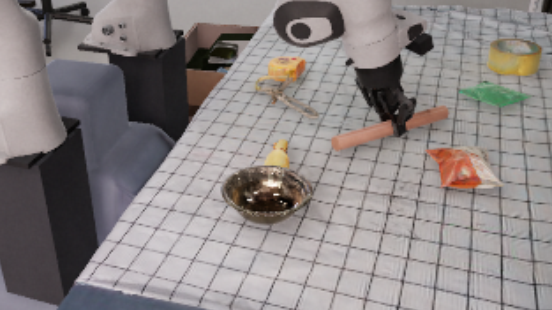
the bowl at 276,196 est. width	12.7 centimetres.
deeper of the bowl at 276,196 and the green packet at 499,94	The green packet.
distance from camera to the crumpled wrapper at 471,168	99.5 centimetres.
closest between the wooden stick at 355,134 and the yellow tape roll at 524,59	The wooden stick.
